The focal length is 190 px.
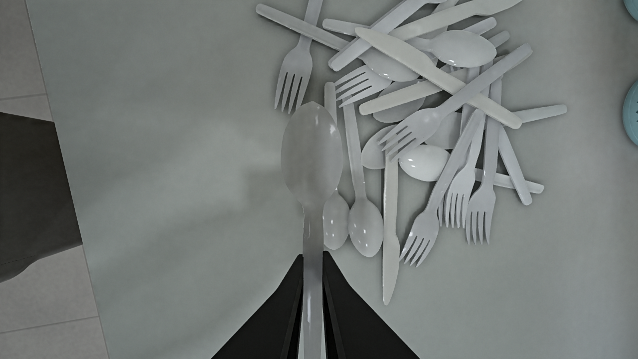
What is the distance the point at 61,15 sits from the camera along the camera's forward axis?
0.520ft

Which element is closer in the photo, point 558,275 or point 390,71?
point 390,71

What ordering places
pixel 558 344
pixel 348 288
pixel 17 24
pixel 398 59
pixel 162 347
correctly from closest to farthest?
1. pixel 348 288
2. pixel 398 59
3. pixel 162 347
4. pixel 558 344
5. pixel 17 24

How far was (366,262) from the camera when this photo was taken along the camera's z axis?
186 millimetres

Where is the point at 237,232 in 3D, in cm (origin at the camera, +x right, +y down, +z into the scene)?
(-7.6, 4.9, 17.8)

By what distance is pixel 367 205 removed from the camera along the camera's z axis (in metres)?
0.176

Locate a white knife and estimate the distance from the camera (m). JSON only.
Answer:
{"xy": [388, 256], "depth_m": 0.182}

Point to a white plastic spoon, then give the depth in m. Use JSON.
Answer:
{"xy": [456, 48], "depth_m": 0.160}

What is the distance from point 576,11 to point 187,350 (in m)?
0.489

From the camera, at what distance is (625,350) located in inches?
8.23

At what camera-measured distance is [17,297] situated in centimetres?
103.0

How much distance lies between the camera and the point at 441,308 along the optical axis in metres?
0.194

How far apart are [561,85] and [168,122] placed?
0.369 m

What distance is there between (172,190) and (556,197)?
1.215 feet

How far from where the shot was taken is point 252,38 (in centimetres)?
16.8

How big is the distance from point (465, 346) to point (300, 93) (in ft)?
0.980

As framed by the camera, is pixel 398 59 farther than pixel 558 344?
No

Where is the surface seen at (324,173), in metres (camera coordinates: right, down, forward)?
(0.003, -0.003, 0.106)

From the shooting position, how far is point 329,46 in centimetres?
16.6
